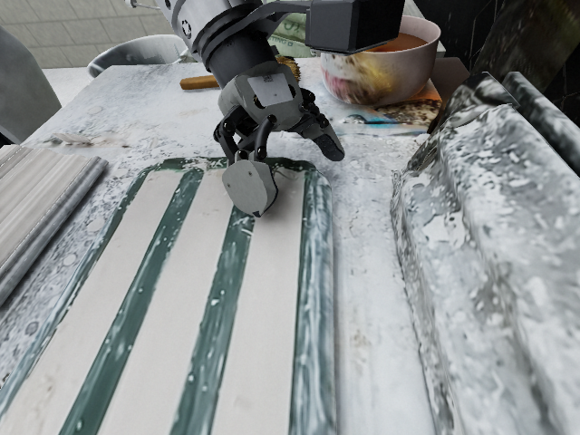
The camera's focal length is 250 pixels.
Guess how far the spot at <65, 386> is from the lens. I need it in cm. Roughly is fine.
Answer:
17 centimeters
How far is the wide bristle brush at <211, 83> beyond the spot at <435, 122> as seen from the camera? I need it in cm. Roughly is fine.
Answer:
8 centimeters
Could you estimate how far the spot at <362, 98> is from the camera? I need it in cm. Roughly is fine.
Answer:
37 centimeters
